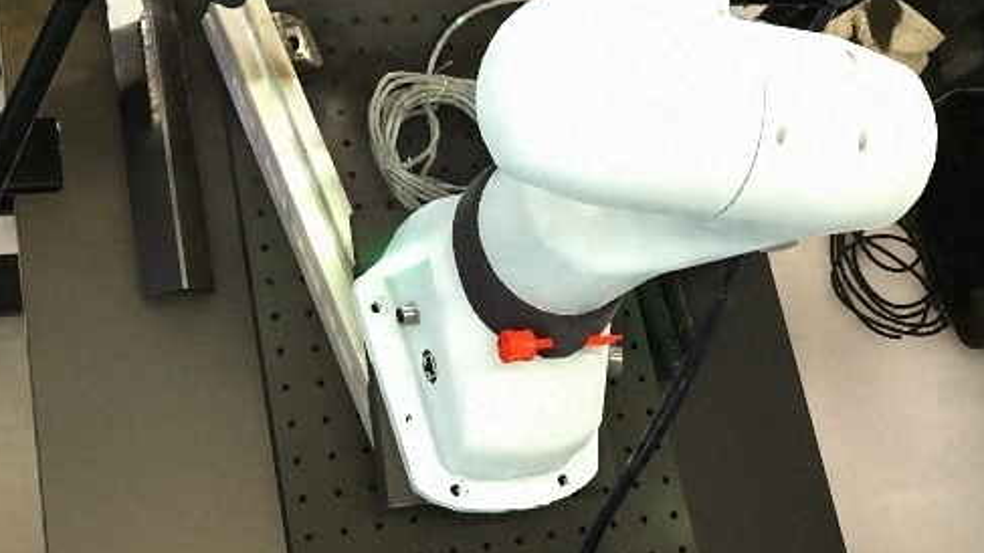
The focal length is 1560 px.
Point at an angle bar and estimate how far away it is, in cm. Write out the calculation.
Pixel: (158, 83)
Opposite edges: (121, 133), (193, 124)
Apparent size = √((193 - 121)² + (133 - 124)²) = 73 px
True size ≈ 5.3 cm
Depth = focal length · true size / apparent size = 1560 · 5.3 / 73 = 113.3 cm
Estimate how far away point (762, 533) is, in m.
1.182
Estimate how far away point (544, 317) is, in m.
0.966
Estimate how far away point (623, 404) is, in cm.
117.1
